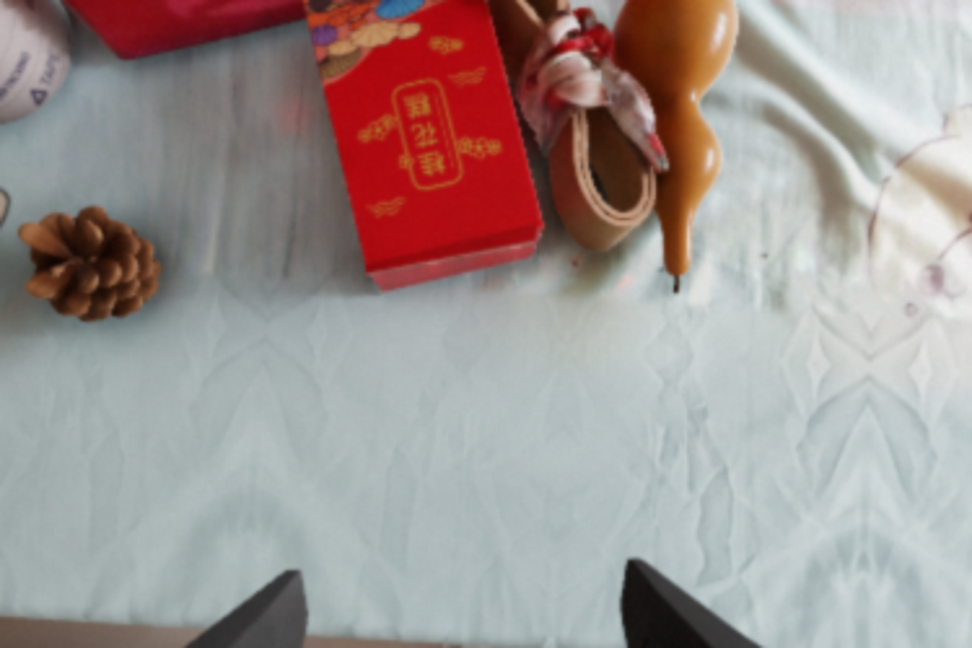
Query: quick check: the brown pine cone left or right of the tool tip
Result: left
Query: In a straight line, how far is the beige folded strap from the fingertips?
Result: 19.4 cm
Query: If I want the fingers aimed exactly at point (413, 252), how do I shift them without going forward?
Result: left by 2.2 cm; up by 4.6 cm
